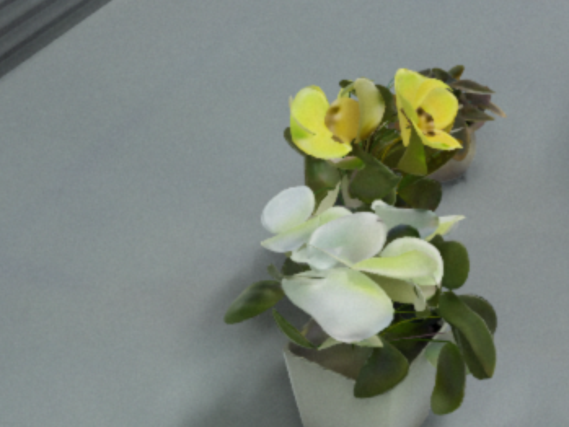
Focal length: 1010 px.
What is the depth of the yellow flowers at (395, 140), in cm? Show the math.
Actual size ≈ 10.1 cm
Endpoints: (290, 145), (456, 138)
Size in the image = sqrt((456 - 290)^2 + (145 - 138)^2) = 166 px
Distance = focal length * actual size / size in the image = 1010 * 10.1 / 166 = 61.5 cm
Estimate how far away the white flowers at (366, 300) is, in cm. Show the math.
Actual size ≈ 14.0 cm
Endpoints: (286, 189), (448, 413)
Size in the image = sqrt((448 - 286)^2 + (413 - 189)^2) = 276 px
Distance = focal length * actual size / size in the image = 1010 * 14.0 / 276 = 51.2 cm
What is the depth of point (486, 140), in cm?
83.0
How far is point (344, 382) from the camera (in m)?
0.514
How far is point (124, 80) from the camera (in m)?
0.920
